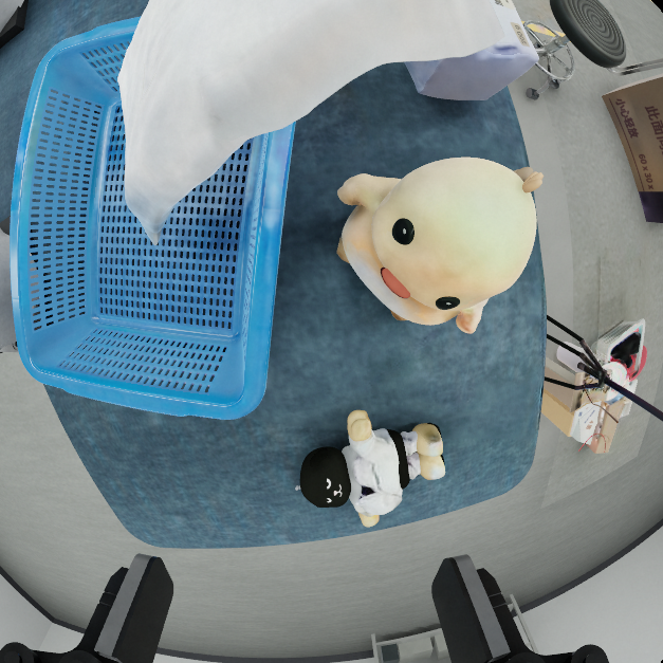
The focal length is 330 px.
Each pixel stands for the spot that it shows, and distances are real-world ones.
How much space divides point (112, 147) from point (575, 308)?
1.600 m

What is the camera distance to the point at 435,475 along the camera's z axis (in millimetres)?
369

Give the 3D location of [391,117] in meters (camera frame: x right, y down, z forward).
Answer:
(0.068, -0.225, 0.299)

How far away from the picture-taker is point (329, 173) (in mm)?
313

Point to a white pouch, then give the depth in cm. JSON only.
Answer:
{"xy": [187, 78], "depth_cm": 9.6}

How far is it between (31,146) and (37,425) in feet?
5.554

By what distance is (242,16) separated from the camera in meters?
0.071

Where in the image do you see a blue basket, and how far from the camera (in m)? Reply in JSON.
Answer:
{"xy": [259, 222], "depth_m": 0.223}

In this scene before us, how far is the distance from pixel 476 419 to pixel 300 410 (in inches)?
9.24

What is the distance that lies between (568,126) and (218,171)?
4.822 feet

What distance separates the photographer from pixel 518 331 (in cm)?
37.8

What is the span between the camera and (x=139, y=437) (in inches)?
15.12

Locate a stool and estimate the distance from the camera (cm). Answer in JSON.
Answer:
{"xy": [546, 50], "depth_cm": 71.2}

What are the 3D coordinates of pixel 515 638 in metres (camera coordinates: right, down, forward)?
(0.050, 0.078, 0.050)

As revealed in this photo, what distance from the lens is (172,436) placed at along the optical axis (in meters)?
0.386

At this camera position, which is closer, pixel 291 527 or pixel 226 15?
pixel 226 15

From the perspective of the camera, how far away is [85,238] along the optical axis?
0.292 metres

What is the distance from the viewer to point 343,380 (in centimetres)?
37.8

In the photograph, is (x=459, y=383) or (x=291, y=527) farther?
(x=291, y=527)

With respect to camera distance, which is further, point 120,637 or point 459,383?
point 459,383

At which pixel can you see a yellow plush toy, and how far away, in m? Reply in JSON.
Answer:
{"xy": [442, 253], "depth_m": 0.165}
